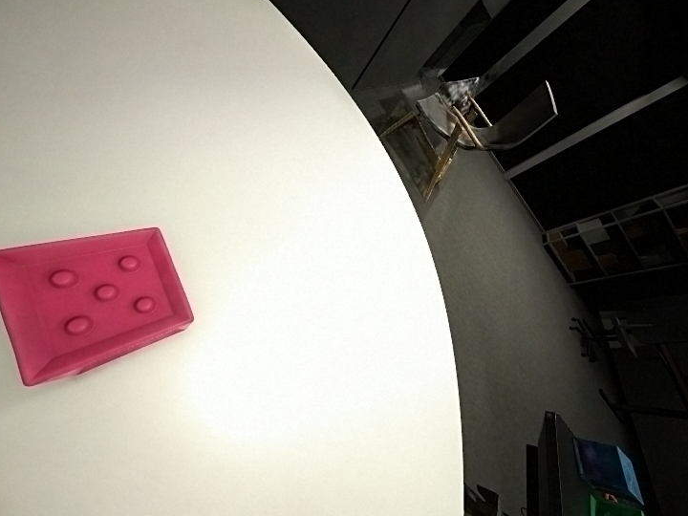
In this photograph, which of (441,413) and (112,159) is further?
(441,413)

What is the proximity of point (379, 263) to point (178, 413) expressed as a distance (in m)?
0.229

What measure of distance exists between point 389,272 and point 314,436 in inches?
7.36

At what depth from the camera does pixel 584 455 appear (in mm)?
367

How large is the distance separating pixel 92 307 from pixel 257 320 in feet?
0.318

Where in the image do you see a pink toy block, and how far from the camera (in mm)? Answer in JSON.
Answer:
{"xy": [96, 293], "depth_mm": 98}

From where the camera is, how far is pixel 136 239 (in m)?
0.111

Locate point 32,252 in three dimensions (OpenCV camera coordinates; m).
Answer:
(-0.127, -0.002, 0.090)

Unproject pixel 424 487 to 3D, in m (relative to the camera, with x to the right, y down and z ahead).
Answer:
(0.078, 0.222, 0.217)

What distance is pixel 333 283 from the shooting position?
0.770 feet

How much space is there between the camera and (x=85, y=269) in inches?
3.91

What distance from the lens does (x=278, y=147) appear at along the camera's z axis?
25.4 centimetres

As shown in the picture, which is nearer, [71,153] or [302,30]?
[71,153]

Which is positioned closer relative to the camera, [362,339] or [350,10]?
[362,339]

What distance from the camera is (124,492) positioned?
0.381 feet

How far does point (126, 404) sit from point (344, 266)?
0.192 meters

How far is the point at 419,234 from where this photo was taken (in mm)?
365

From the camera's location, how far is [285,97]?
290mm
